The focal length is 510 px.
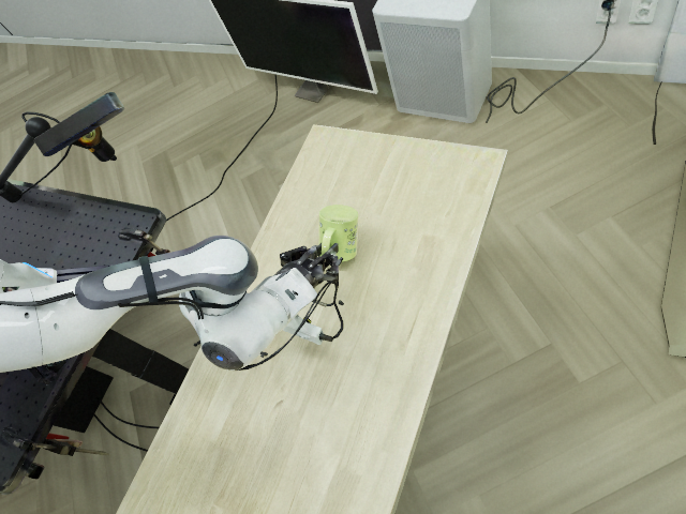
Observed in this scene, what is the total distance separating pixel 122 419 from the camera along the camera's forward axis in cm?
190.3

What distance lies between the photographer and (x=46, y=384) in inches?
44.00

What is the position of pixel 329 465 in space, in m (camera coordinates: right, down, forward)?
(-0.025, 0.385, 0.949)

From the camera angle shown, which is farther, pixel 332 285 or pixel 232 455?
pixel 332 285

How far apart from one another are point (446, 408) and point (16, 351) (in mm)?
1253

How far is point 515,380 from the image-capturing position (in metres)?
1.59

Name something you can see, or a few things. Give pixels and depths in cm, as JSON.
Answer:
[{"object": "green mug", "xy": [337, 225], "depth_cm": 105.2}, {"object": "screen", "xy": [294, 50], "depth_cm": 215.6}]

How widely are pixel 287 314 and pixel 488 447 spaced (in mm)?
949

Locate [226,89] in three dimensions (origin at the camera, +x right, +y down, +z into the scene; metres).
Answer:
(-0.599, -0.864, 2.643)

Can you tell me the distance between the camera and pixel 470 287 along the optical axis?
69.91 inches

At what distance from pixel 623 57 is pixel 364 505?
1913mm

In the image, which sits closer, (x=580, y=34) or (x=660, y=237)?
(x=660, y=237)

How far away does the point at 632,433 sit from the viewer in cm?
144.1

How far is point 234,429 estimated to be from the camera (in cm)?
103.1

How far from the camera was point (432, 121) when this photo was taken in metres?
2.17

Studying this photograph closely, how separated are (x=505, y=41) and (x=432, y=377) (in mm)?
1652

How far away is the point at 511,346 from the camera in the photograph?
64.70 inches

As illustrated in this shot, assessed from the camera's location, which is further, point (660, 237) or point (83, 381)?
point (83, 381)
